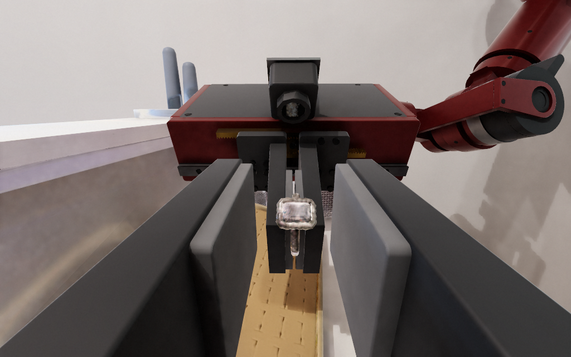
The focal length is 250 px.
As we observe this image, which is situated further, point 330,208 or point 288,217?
point 330,208

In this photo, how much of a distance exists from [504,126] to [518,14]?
0.764 feet

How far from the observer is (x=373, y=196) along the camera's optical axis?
4.4 centimetres

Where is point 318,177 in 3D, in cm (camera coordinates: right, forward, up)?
(1.5, 10.9, 0.0)

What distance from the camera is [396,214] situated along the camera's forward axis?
1.41 inches

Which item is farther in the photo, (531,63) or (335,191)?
(531,63)

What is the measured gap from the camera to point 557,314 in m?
0.020

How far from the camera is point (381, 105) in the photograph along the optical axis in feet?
0.537

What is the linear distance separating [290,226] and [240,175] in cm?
2.4

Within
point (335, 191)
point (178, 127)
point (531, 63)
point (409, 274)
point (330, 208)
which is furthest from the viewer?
point (330, 208)

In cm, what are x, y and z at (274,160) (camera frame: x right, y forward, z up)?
(-0.5, 12.2, 0.9)

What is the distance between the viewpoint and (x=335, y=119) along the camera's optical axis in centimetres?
14.4

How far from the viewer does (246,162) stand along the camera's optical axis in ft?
0.471

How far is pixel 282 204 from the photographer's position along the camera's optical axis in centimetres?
7.4

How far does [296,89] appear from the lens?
0.119 meters

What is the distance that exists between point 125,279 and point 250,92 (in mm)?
182
